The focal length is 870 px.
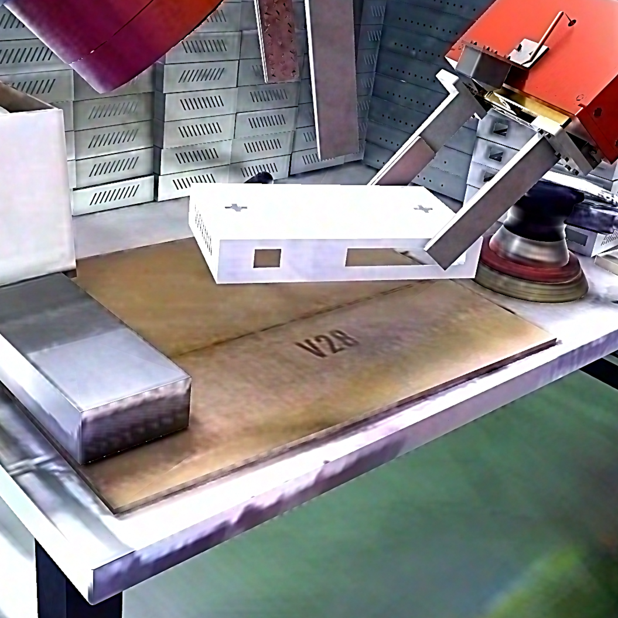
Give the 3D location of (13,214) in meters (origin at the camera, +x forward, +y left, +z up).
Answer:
(0.619, 0.207, 0.066)

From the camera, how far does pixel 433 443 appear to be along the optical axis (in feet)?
5.140

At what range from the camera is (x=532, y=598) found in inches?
49.04

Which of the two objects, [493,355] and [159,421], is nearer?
[159,421]

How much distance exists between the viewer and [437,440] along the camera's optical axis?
5.178ft

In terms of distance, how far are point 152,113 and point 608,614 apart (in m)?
0.934

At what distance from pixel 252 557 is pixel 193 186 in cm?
82.6

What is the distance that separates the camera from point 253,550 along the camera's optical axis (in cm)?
127.0

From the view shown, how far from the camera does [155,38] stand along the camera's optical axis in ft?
0.589

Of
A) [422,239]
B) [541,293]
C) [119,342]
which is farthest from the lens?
[541,293]

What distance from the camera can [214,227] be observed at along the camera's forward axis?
0.497m

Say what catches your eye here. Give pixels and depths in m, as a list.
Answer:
- white box (299,217): 0.525 m
- grey metal block (142,391): 0.513 m

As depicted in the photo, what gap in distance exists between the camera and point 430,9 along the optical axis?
980mm

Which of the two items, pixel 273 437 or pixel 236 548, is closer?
pixel 273 437

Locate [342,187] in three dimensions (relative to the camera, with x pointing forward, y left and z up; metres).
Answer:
(0.586, -0.022, 0.081)

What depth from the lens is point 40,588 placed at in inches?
22.33

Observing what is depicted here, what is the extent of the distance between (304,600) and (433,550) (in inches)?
9.11

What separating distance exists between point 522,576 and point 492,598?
0.242 ft
